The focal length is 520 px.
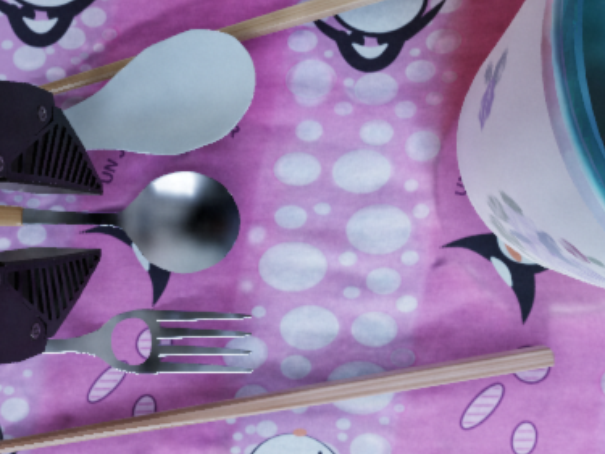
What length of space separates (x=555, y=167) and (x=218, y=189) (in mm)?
123

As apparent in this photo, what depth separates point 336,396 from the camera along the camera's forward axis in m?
0.20

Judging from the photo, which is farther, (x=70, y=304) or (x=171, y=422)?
(x=171, y=422)

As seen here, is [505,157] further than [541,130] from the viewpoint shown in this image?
Yes

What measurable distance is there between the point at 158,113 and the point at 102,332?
0.09 metres

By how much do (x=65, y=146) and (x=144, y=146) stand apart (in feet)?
0.13

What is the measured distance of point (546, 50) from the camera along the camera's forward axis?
4.19 inches

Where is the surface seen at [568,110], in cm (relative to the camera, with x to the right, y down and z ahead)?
(4.9, -2.2, 10.0)

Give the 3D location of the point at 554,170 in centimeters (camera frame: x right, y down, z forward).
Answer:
(5.4, -1.2, 11.6)

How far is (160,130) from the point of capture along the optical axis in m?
0.21

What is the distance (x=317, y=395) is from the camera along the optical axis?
20.1 centimetres

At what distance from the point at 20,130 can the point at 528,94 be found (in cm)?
13.0

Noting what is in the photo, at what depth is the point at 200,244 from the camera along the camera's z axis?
0.674 ft

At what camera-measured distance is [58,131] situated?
16.0cm

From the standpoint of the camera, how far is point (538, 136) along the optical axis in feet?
0.39

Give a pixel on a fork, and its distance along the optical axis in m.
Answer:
(150, 317), 0.209 m

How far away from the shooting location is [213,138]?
0.640 ft

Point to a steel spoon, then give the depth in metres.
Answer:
[168,218], 0.208 metres

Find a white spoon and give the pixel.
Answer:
(154,118)

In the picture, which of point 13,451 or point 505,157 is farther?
point 13,451

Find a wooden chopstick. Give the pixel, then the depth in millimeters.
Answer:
[242,404], 201 millimeters
